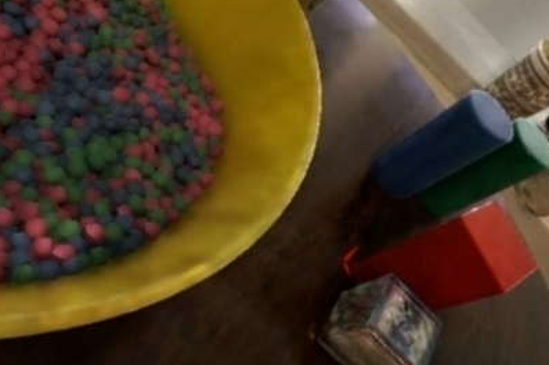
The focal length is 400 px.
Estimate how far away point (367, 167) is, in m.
0.224
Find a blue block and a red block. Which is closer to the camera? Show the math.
Blue block: at (459, 125), depth: about 18.1 cm
Red block: at (469, 260), depth: about 14.1 cm
Compare the depths: 14.1 < 18.1
Closer to the camera: red block
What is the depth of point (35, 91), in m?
0.119
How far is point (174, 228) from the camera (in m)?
0.113
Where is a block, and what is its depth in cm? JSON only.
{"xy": [380, 325], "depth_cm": 14.4}
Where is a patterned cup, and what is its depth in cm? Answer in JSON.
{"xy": [509, 91], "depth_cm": 58.5}
